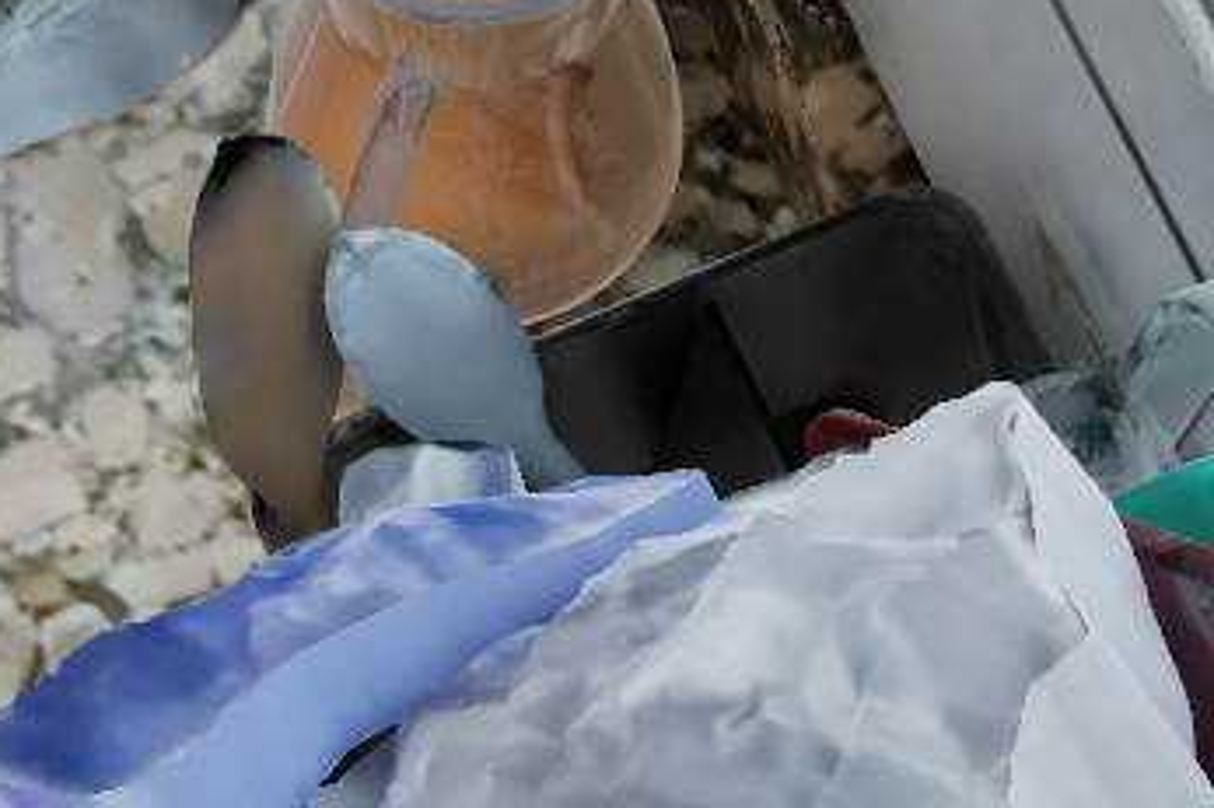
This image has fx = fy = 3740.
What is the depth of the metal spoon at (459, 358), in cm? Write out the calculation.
Real span ≈ 3.4 cm
Edges: (392, 415), (513, 314)
Span in the image = √((513 - 392)² + (415 - 314)²) = 158 px
Depth = focal length · real span / span in the image = 3740 · 3.4 / 158 = 80.5 cm
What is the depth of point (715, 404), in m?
0.87
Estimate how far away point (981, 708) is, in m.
0.52
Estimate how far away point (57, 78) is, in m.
1.13
